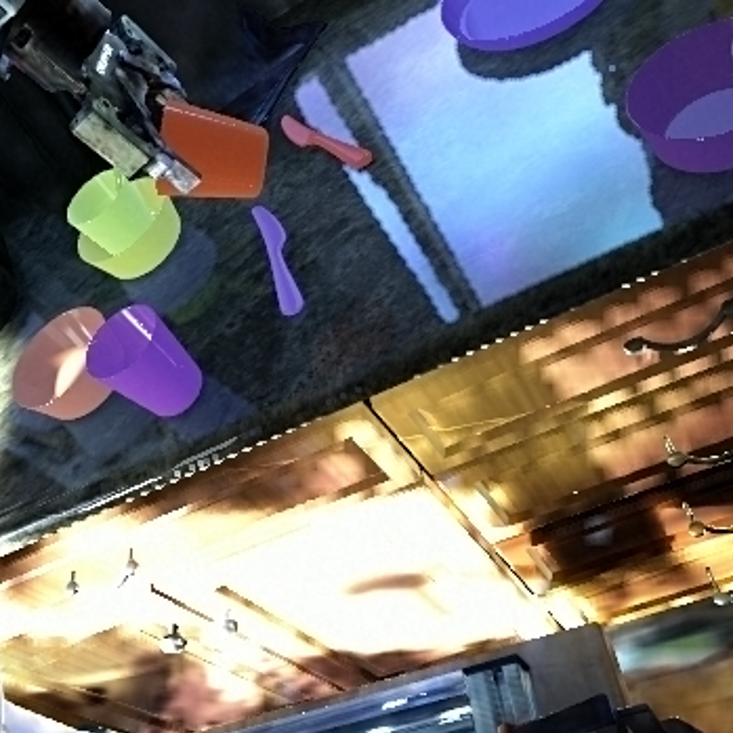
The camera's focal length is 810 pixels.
Q1. Could you tell me the width of the purple cup at x=158, y=385? Round it.
A1. approx. 7 cm

Q2. Report the longest visible dimension of the purple cup at x=158, y=385. Round it.
A2. approx. 10 cm

Q3. At what distance from the camera does the purple cup at x=158, y=385 appear? Round it.
A3. approx. 69 cm

